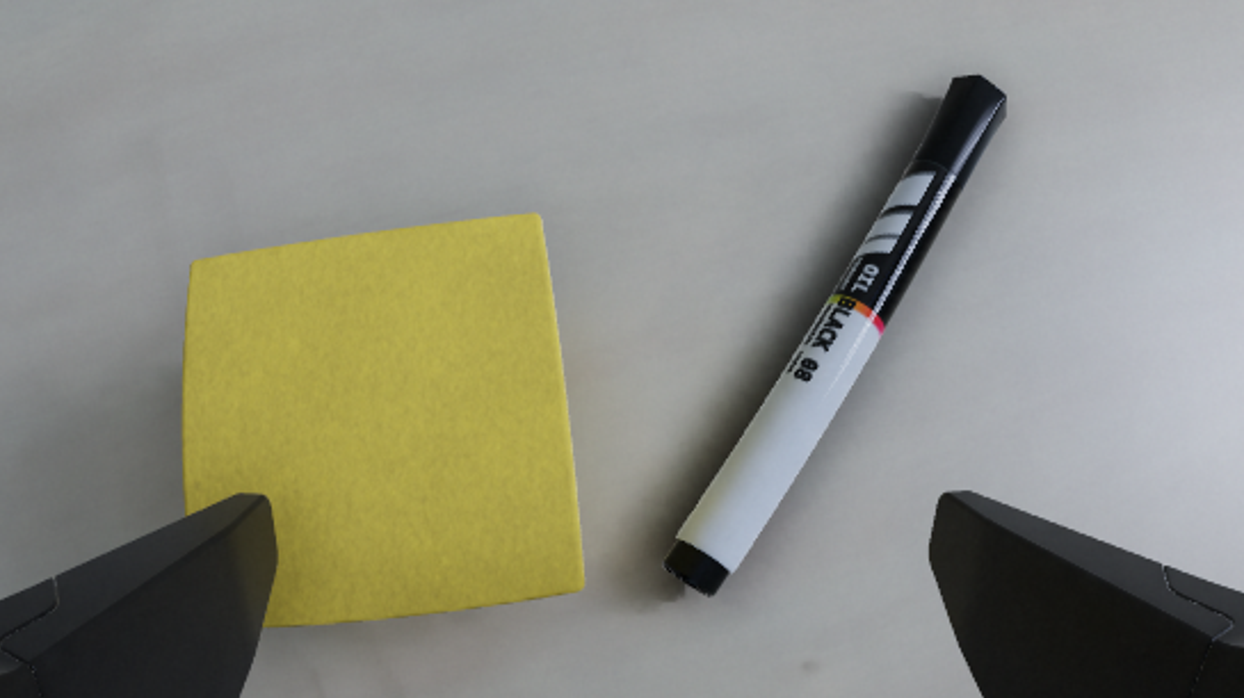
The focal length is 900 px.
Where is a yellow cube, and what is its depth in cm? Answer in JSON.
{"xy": [400, 331], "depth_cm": 13.7}
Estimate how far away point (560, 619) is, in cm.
18.4
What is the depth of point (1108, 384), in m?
0.203
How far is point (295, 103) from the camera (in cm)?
20.8
